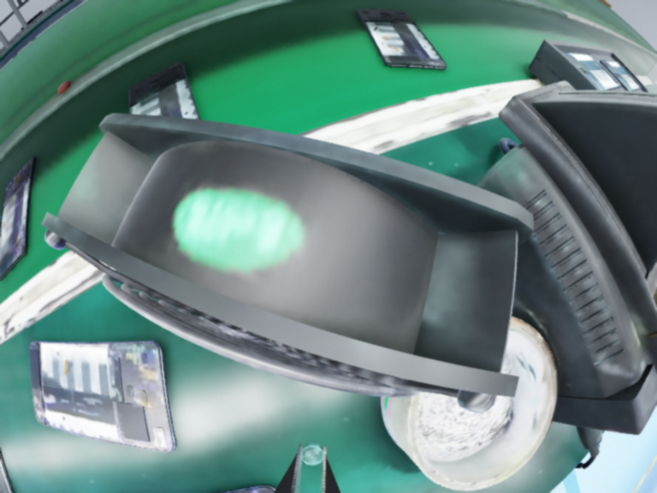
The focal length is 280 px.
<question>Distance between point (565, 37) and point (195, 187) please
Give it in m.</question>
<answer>Straight line: 0.833 m.</answer>
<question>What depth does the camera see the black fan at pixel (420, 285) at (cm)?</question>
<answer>Looks like 5.9 cm.</answer>
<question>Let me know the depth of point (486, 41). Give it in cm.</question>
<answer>29.8 cm, roughly.</answer>
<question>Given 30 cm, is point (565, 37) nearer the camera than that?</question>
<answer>no</answer>
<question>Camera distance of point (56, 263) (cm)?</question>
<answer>It's about 16.8 cm away.</answer>
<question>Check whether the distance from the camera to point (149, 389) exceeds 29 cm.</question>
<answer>no</answer>
